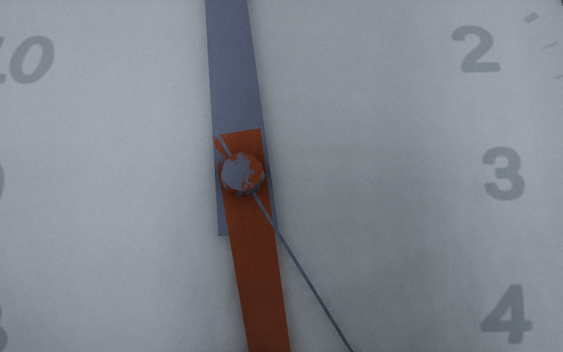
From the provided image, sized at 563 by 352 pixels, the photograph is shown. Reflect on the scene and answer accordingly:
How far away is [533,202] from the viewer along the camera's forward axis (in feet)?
0.244

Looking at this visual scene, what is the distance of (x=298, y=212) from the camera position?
0.074 metres

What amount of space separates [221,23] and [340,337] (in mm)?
39

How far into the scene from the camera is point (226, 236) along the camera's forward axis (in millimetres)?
74

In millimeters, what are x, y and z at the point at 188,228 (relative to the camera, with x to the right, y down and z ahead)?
(-10, 6, 74)

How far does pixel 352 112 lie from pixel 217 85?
1.6 cm

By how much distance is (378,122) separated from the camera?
0.254 ft

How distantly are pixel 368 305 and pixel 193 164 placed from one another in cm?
2.5

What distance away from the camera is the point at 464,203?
0.074 meters

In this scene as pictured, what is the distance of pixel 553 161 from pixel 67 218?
5.5cm

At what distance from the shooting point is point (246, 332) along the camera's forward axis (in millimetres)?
69

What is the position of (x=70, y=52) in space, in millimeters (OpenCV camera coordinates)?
(-25, -15, 80)

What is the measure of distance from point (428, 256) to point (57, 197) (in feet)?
0.136

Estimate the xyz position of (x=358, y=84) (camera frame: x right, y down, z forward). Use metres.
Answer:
(0.009, -0.011, 0.079)

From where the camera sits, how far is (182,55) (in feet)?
0.263

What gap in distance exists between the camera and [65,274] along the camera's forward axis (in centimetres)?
7.2

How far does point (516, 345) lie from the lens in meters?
0.070
